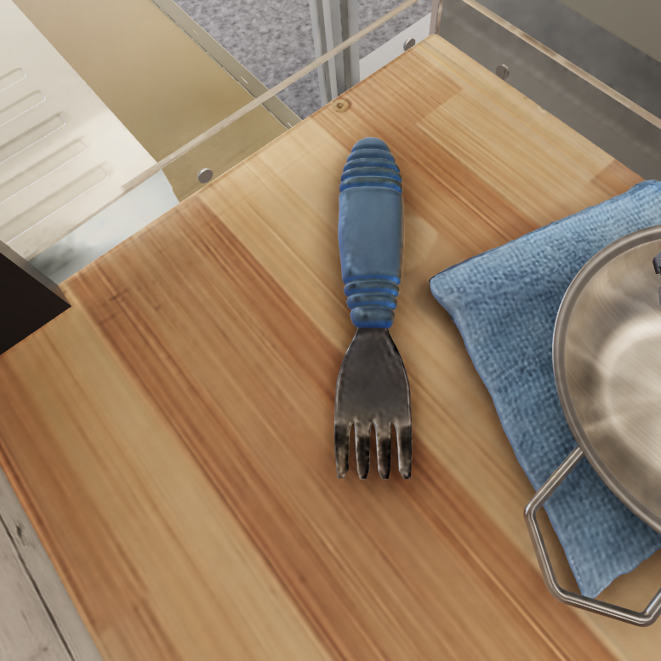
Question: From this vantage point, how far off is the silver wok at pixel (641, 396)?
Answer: 166 millimetres

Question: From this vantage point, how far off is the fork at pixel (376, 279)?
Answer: 181 millimetres

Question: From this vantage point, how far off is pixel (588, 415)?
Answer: 163 millimetres

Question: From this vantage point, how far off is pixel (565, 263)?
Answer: 183 millimetres

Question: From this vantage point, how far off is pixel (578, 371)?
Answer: 167 millimetres

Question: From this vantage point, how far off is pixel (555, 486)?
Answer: 132 millimetres

